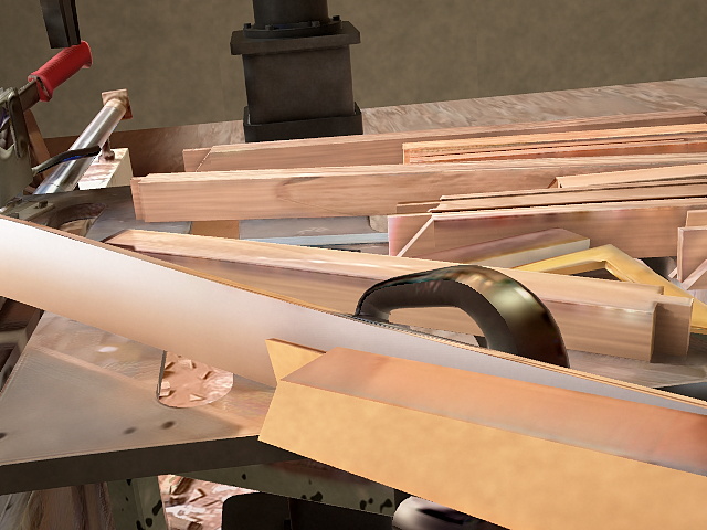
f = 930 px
the spot at (22, 487) depth value: 45 cm
the chrome rod at (93, 134) camera range: 156 cm
depth order the wooden strip at (588, 136) vs the spot at (592, 424) - farther: The wooden strip at (588, 136)
